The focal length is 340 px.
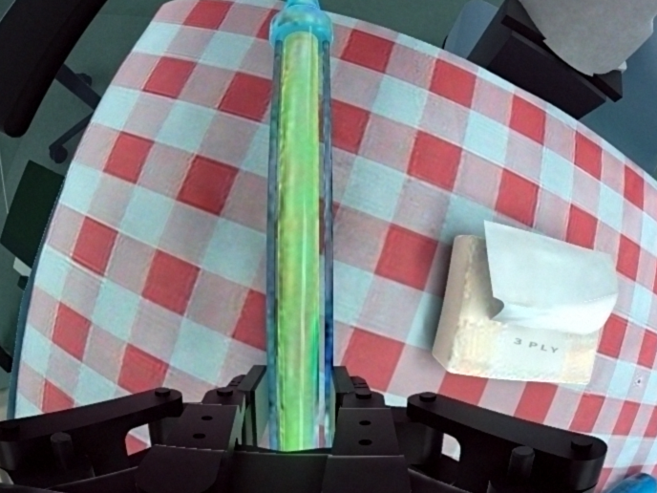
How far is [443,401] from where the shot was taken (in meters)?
0.085

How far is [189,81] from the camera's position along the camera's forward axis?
0.253 meters

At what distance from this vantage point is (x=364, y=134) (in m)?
0.253

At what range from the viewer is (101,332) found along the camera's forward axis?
0.754 feet

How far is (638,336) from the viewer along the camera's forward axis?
0.815 feet

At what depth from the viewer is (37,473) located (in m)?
0.040

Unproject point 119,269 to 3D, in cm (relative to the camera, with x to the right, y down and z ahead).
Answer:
(-16.7, 2.0, 23.6)

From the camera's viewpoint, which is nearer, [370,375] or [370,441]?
[370,441]

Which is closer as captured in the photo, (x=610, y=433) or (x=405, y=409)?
(x=405, y=409)

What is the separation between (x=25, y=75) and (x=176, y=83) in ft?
2.156

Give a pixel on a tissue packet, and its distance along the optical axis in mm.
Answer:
[467,289], 203 mm

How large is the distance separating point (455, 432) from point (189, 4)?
38.7cm

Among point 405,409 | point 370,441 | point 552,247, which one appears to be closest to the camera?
point 370,441

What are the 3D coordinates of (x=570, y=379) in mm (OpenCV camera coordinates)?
(185, 102, 199)

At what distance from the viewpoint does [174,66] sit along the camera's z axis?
254 mm

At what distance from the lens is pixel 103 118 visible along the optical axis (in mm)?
247

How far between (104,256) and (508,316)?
0.986 feet

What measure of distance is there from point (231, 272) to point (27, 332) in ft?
0.738
